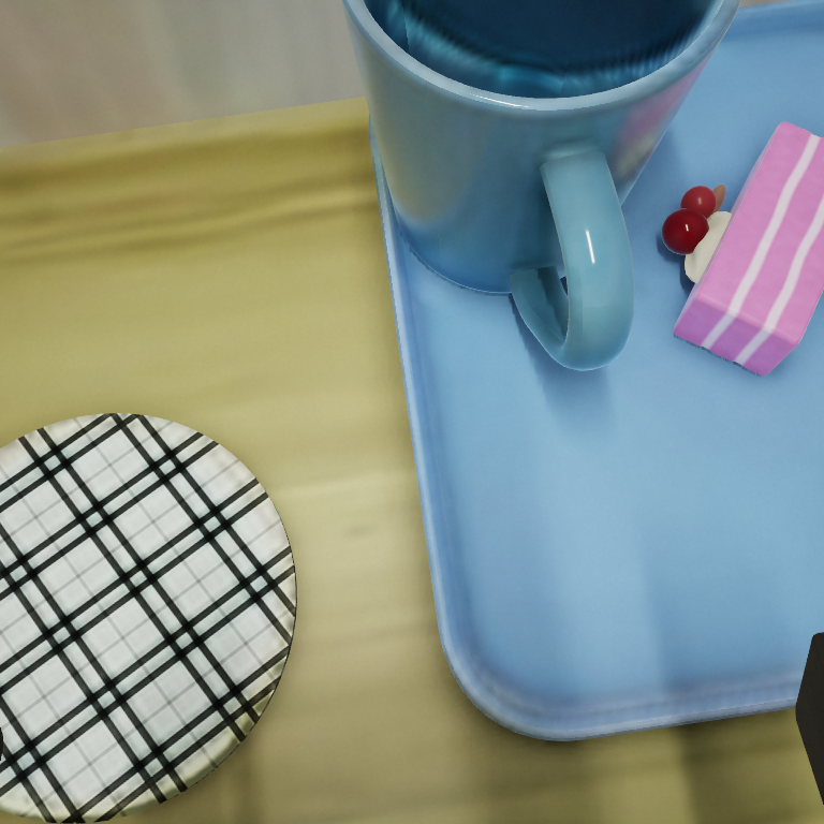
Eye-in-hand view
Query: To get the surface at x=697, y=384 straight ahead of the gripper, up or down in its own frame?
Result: down
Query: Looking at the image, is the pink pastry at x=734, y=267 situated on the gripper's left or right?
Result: right
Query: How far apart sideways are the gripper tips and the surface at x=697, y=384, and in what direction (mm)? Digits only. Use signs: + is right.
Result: 89
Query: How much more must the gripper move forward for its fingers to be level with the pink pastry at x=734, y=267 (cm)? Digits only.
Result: 14.9
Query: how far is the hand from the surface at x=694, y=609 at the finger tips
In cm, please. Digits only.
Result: 15.3
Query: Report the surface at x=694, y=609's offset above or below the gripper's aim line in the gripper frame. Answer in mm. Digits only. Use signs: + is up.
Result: -78
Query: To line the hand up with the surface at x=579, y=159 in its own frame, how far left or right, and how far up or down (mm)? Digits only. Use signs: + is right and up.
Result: [40, 41]
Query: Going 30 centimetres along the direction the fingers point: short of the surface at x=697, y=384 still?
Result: no
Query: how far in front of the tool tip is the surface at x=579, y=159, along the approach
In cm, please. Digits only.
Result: 10.8
